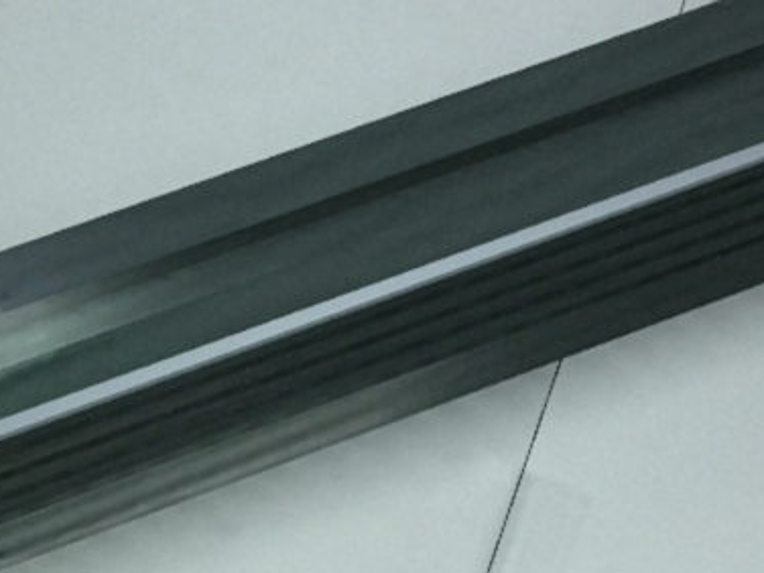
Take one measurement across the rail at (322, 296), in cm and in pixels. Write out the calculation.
Real span ≈ 6.0 cm
Edges: (273, 156), (370, 430)
Span in pixels = √((370 − 273)² + (430 − 156)²) = 291 px
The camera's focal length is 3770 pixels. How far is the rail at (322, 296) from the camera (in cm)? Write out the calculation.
Depth = focal length × real span ÷ span in pixels = 3770 × 6.0 ÷ 291 = 77.7 cm
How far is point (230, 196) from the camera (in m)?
0.741
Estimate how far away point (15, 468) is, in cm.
71.9
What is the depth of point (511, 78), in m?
0.762
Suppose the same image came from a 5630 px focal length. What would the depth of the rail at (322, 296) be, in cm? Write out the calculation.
Depth = focal length × real span ÷ span in pixels = 5630 × 6.0 ÷ 291 = 116.1 cm
